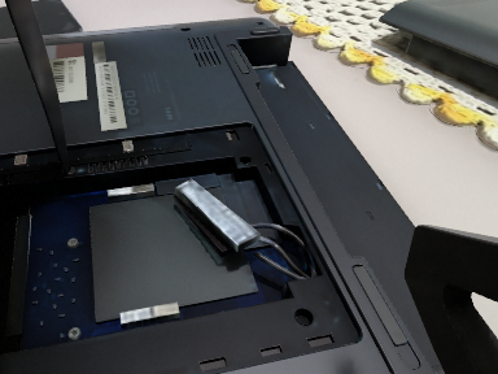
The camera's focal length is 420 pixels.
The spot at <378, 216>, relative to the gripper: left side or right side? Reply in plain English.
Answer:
I'd say right.
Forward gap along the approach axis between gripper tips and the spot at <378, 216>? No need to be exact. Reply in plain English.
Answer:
3 inches in the pointing direction.
